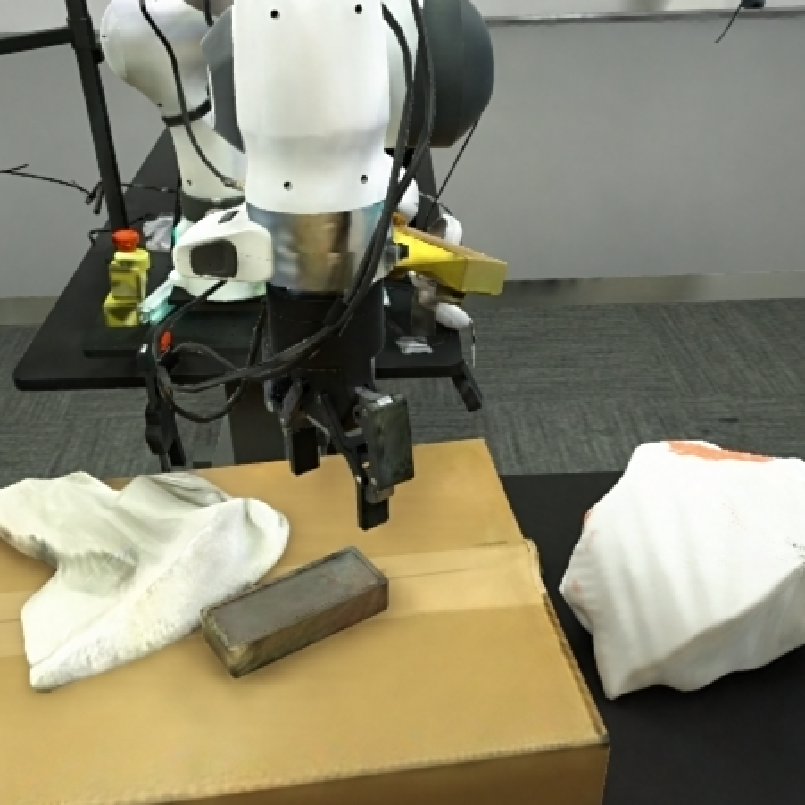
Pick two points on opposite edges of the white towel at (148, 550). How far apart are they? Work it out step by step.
Physical size ≈ 19.0 cm
Opposite edges: (46, 582), (278, 510)
Apparent size = √((278 − 46)² + (582 − 510)²) = 243 px
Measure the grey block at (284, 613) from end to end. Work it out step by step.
Physical size ≈ 13.5 cm
Opposite edges: (210, 647), (379, 570)
Apparent size = √((379 − 210)² + (647 − 570)²) = 186 px
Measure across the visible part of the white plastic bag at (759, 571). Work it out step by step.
Physical size ≈ 21.9 cm
Opposite edges: (716, 446), (788, 651)
Apparent size = √((788 − 716)² + (651 − 446)²) = 217 px
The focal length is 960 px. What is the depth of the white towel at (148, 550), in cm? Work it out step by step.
Depth = focal length × physical size / apparent size = 960 × 19.0 / 243 = 75.1 cm
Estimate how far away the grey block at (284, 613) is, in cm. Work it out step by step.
Depth = focal length × physical size / apparent size = 960 × 13.5 / 186 = 69.7 cm
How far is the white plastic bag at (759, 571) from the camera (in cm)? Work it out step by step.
Depth = focal length × physical size / apparent size = 960 × 21.9 / 217 = 96.9 cm
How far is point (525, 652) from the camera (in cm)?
68.6
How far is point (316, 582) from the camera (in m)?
0.711
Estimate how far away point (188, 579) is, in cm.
72.6
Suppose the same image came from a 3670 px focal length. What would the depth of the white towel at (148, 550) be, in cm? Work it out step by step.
Depth = focal length × physical size / apparent size = 3670 × 19.0 / 243 = 287.0 cm
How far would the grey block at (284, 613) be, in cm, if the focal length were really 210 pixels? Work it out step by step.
Depth = focal length × physical size / apparent size = 210 × 13.5 / 186 = 15.2 cm
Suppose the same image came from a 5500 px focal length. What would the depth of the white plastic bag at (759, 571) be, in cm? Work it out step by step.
Depth = focal length × physical size / apparent size = 5500 × 21.9 / 217 = 555.1 cm
